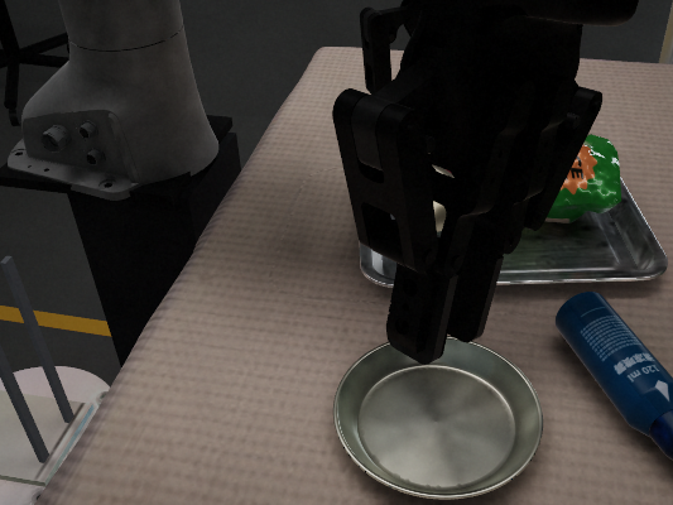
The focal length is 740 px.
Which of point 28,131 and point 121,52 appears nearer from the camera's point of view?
point 121,52

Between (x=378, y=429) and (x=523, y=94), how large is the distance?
1.078 feet

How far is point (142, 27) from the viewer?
676mm

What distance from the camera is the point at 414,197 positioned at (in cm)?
21.5

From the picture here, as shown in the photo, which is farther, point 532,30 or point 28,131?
point 28,131

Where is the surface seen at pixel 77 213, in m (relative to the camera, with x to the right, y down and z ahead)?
(-0.279, -0.042, 0.798)

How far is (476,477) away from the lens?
1.543 ft

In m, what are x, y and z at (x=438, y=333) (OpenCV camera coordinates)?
(0.037, 0.029, 0.262)

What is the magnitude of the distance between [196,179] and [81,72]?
0.15m

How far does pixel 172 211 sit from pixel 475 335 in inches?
20.95

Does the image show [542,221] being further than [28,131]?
No

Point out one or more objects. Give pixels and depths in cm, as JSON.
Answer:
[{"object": "blue bottle", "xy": [616, 375], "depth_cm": 49.2}, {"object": "silver metal plate", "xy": [461, 424], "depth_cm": 50.3}]

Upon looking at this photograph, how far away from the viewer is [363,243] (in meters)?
0.24

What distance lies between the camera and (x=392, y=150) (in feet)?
0.66

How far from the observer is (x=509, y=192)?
0.864ft

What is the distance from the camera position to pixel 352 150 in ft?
0.71

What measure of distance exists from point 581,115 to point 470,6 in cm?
9.4

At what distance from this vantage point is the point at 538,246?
65.6 cm
